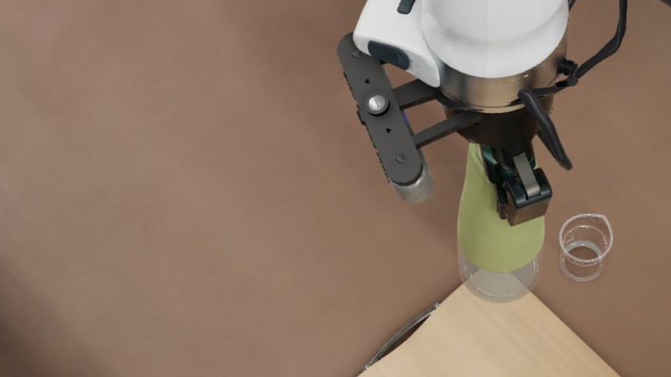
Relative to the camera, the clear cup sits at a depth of 1.3 metres.
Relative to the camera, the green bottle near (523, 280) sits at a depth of 1.2 metres.
